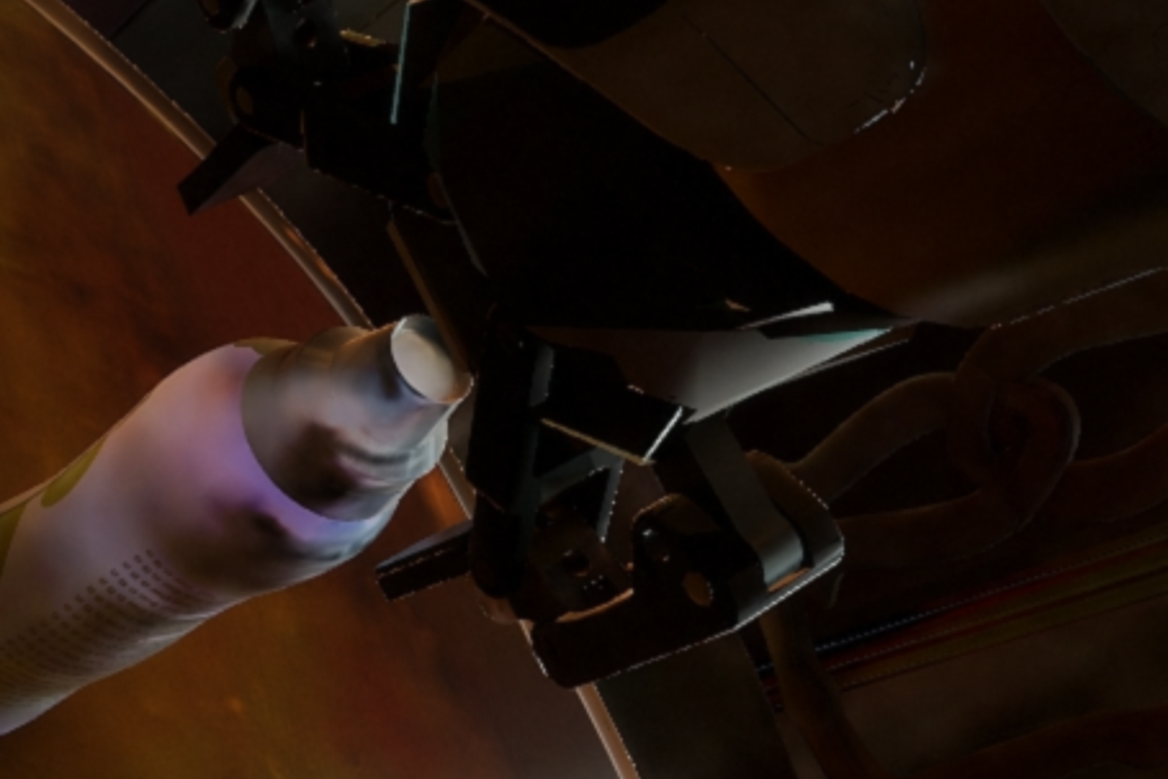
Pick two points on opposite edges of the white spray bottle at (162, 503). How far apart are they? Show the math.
Real size ≈ 5.0 cm
Edge pixels: (120, 420), (218, 612)
Size in the image = √((218 − 120)² + (612 − 420)²) = 216 px
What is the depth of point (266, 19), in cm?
32.1
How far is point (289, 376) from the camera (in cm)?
35.6
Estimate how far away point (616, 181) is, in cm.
22.6
